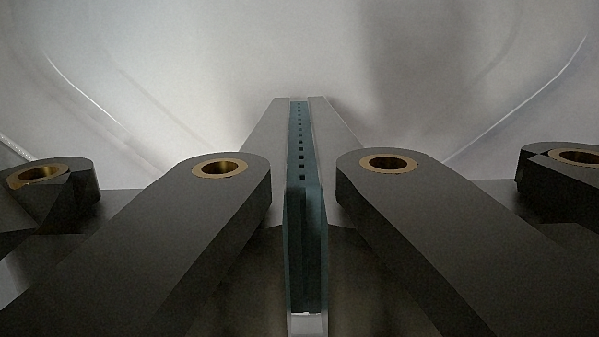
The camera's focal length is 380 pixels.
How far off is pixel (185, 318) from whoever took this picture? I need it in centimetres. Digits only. 2.4
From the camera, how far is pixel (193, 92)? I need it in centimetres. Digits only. 11.7
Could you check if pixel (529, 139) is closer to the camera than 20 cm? yes
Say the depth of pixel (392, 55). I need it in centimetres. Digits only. 11.2
